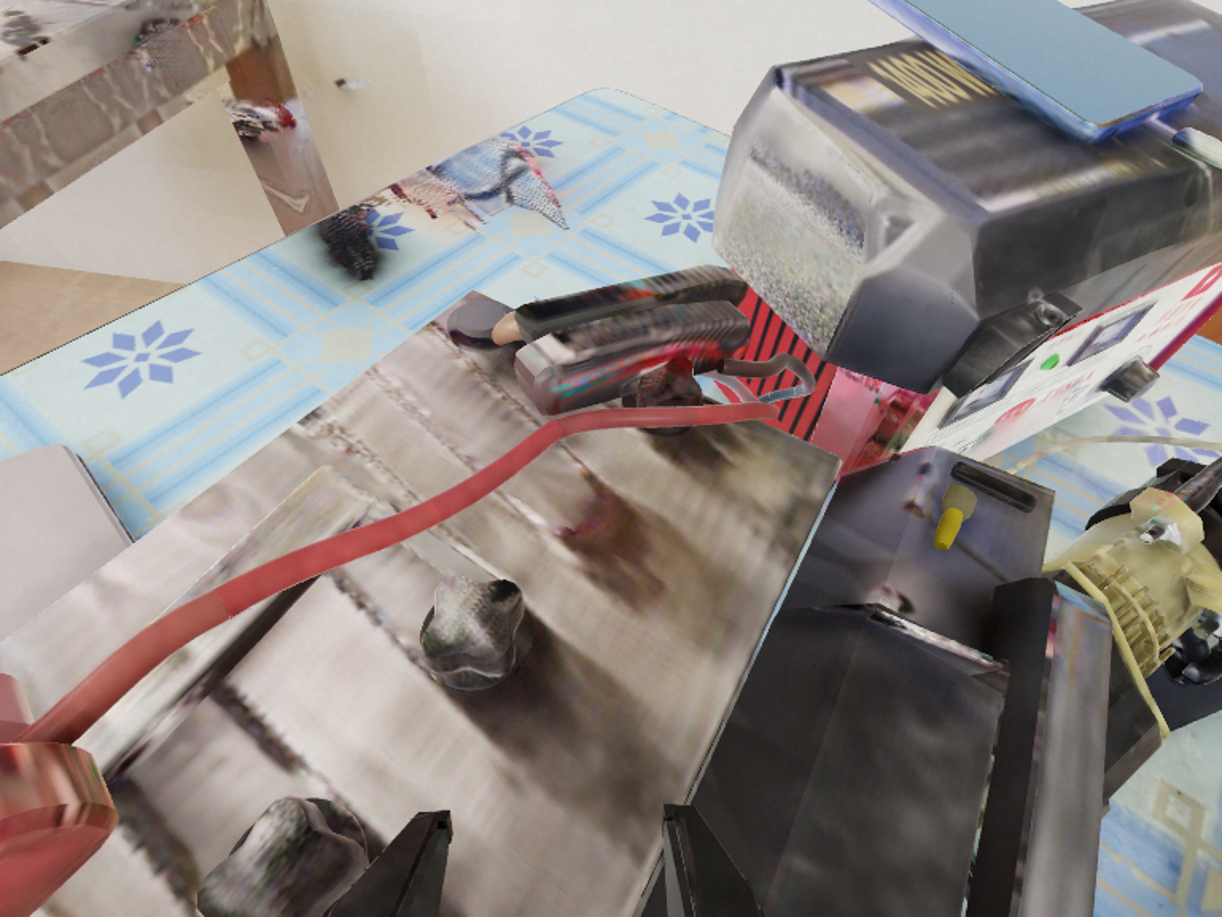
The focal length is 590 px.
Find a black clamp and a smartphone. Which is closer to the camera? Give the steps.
Black clamp: at (599, 330), depth ≈ 15.1 cm
Smartphone: at (1065, 77), depth ≈ 26.4 cm
Comparison: 15.1 < 26.4
Closer to the camera: black clamp
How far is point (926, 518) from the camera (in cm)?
20.7
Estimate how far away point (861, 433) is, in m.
0.31
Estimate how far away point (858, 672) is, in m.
0.18
